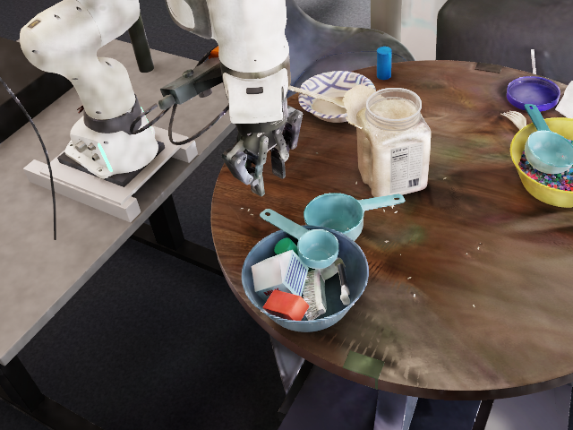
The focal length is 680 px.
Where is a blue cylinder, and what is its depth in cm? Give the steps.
Location: (384, 55)
Endpoints: (384, 46), (384, 79)
Size in pixels = 79 - 46 = 33 px
True size ≈ 6.5 cm
Depth = focal length × true size / size in pixels = 680 × 6.5 / 33 = 133.9 cm
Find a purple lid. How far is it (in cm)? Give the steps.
Location: (524, 95)
Endpoints: (506, 93), (560, 93)
Size in pixels = 560 - 506 = 54 px
True size ≈ 10.0 cm
Depth = focal length × true size / size in pixels = 680 × 10.0 / 54 = 125.9 cm
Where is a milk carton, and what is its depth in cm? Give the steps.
Location: (272, 270)
Endpoints: (253, 279), (307, 271)
Size in pixels = √((307 - 253)² + (279 - 271)²) = 55 px
True size ≈ 8.1 cm
Depth = focal length × true size / size in pixels = 680 × 8.1 / 55 = 100.1 cm
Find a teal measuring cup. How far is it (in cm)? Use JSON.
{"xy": [346, 216], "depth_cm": 108.4}
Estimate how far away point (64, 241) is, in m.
1.484
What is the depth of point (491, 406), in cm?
130.6
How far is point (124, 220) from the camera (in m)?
1.512
